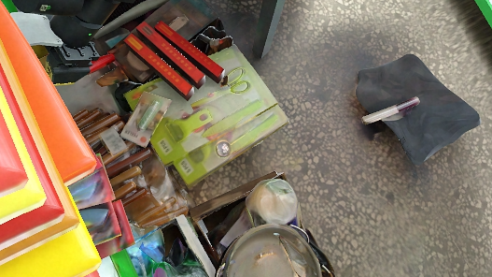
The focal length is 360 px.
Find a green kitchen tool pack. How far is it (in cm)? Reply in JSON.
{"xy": [207, 113], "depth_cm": 94.1}
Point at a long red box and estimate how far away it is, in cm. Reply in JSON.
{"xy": [166, 68], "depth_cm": 89.4}
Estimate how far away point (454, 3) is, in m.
1.48
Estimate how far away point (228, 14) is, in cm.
126.0
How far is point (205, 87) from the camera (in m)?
0.96
